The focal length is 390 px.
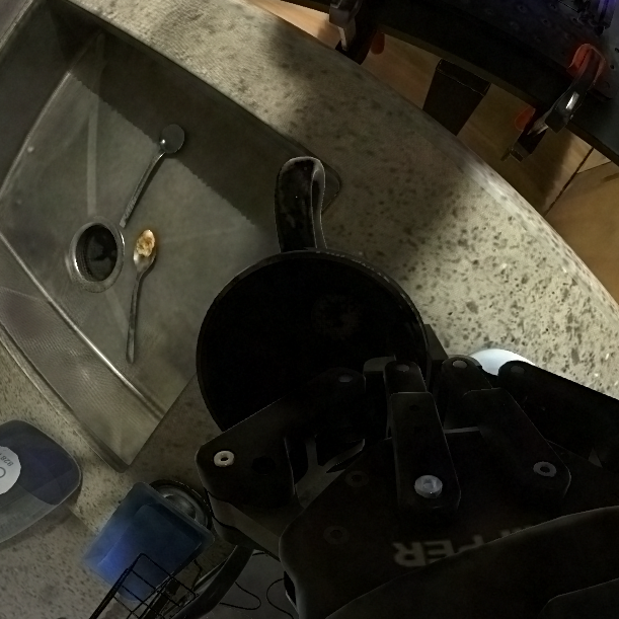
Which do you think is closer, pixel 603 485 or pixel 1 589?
pixel 603 485

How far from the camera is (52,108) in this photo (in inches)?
19.44

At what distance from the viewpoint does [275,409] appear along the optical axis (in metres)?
0.102

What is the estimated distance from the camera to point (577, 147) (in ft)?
3.257

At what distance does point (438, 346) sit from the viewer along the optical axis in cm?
13.9

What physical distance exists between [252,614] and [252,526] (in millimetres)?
391

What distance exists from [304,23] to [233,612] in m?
1.475

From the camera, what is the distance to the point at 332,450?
0.387 feet

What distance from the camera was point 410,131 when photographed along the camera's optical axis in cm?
28.6

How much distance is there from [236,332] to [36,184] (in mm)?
578

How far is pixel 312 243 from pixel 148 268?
1.372 feet

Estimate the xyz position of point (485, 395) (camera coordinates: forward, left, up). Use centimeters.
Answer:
(9.4, -4.6, -2.3)

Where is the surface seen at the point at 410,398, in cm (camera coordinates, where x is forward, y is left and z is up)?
(9.6, -2.6, -2.3)

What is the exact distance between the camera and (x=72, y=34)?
42.8cm

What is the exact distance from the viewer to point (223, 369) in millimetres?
164

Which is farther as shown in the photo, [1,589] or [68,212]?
[68,212]

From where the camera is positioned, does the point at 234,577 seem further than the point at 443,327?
No
